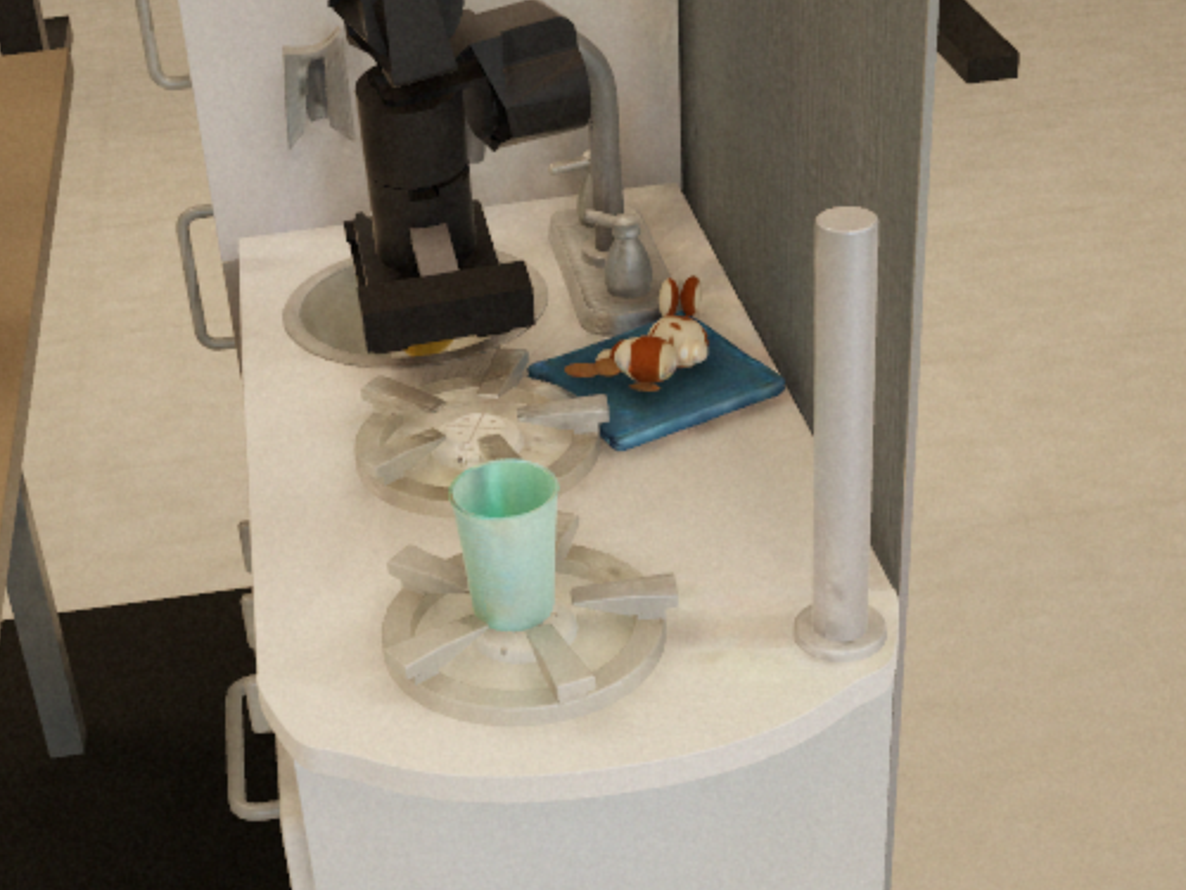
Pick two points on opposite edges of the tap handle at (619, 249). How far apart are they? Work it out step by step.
True size ~ 5.0 cm
Edge pixels: (611, 216), (631, 298)
Apparent size = sqrt((631 - 611)**2 + (298 - 216)**2) = 84 px
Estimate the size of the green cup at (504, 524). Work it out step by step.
True size ~ 7.7 cm
Edge pixels: (504, 461), (504, 631)
Apparent size = 631 - 461 = 170 px
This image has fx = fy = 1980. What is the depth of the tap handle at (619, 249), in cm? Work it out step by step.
Depth = focal length * true size / apparent size = 1980 * 5.0 / 84 = 117.9 cm
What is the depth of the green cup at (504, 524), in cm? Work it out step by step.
Depth = focal length * true size / apparent size = 1980 * 7.7 / 170 = 89.7 cm
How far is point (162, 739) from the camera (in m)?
1.675
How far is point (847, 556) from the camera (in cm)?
85.9
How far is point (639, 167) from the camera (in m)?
1.313
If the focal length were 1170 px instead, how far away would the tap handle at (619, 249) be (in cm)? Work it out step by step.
Depth = focal length * true size / apparent size = 1170 * 5.0 / 84 = 69.6 cm
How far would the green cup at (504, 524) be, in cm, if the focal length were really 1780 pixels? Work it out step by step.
Depth = focal length * true size / apparent size = 1780 * 7.7 / 170 = 80.6 cm
